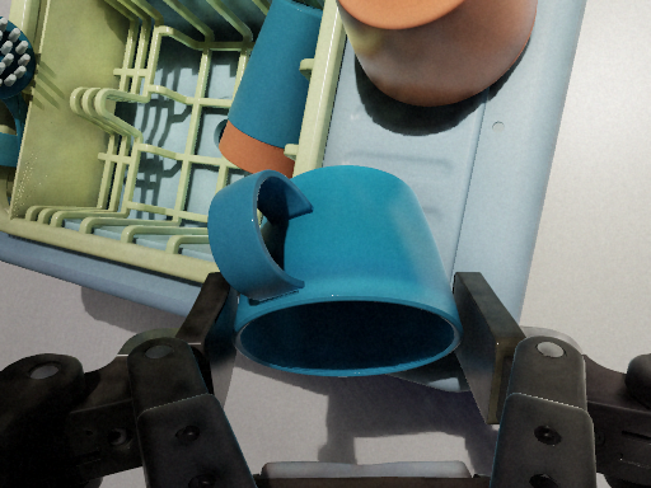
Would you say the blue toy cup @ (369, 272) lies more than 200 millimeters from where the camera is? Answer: No
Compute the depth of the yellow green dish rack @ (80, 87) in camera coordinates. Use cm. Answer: 25.9 centimeters
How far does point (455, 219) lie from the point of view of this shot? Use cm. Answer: 16.0 centimeters
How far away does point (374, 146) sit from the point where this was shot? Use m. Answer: 0.173 meters
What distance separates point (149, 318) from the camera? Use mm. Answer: 335 millimeters
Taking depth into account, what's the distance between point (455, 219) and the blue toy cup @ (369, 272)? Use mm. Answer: 62 millimeters
